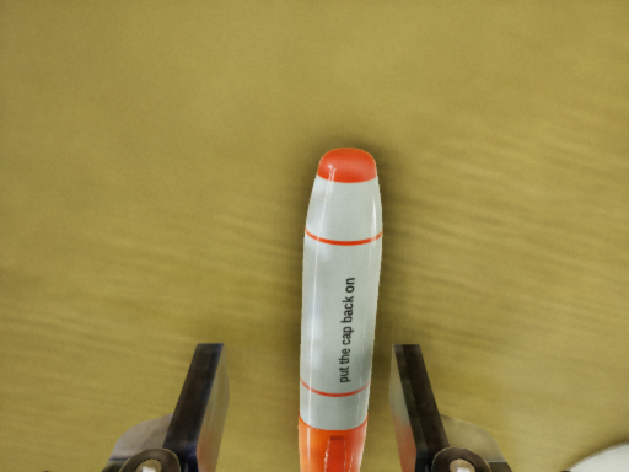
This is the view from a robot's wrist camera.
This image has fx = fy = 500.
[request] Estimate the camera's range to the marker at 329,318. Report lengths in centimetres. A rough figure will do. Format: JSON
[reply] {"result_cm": 13}
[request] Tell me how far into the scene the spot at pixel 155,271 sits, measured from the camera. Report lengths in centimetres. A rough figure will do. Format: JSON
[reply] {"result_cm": 14}
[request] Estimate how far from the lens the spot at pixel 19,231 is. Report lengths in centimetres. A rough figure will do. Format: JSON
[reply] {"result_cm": 14}
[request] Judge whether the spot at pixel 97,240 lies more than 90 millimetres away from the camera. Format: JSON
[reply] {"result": true}
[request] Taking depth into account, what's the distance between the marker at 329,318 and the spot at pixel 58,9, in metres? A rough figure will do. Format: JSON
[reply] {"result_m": 0.09}
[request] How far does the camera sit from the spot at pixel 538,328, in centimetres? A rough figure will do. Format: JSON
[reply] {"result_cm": 15}
